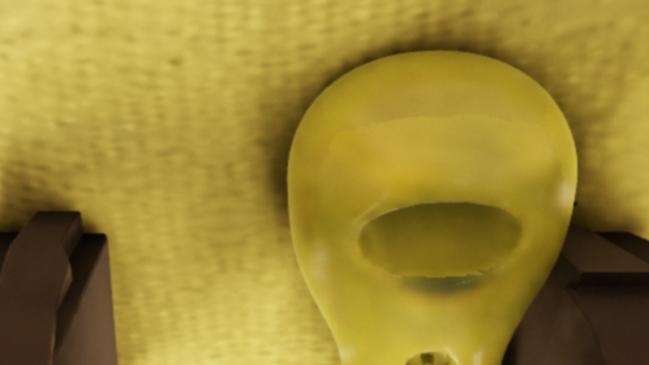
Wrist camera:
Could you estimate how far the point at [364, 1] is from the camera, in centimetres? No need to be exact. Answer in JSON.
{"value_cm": 7}
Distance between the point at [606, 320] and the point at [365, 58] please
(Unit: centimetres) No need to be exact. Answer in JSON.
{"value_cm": 3}
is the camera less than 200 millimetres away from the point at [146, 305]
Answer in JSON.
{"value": true}
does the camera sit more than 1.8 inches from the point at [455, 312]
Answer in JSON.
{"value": true}
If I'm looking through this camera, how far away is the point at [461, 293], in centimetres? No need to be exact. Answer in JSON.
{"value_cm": 8}
